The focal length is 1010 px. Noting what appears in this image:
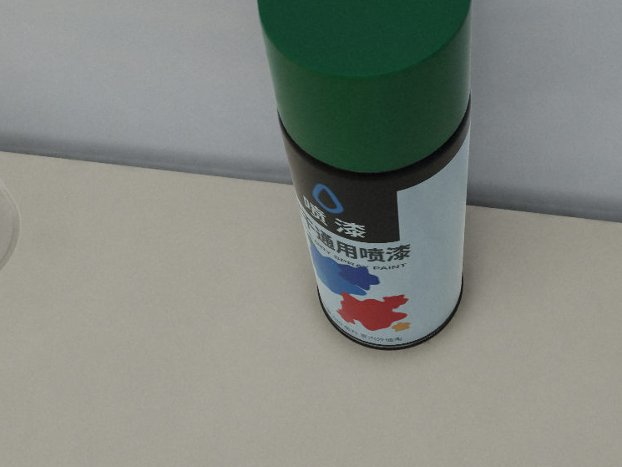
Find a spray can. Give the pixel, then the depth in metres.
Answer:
(396, 298), 0.397 metres

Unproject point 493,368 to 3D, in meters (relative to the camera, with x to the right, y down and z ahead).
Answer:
(0.079, 0.058, 0.436)

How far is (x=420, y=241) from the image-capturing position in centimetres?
36.0

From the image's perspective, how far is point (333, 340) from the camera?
1.477ft

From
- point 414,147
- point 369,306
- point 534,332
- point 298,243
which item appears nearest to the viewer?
point 414,147

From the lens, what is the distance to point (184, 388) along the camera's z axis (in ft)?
1.47

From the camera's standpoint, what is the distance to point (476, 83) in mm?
409

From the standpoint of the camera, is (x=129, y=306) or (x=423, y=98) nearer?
(x=423, y=98)

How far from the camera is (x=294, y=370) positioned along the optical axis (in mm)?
446

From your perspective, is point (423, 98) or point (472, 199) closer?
point (423, 98)

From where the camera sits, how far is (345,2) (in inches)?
11.26

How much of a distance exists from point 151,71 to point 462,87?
18.6 cm

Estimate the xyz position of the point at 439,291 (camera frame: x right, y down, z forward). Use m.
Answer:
(0.052, 0.024, 0.410)

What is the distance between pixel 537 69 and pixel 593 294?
11.2 cm

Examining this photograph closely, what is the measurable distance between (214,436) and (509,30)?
0.21m

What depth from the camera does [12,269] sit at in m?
0.48

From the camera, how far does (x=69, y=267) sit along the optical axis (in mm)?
482

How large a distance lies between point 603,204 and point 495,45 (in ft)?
0.40
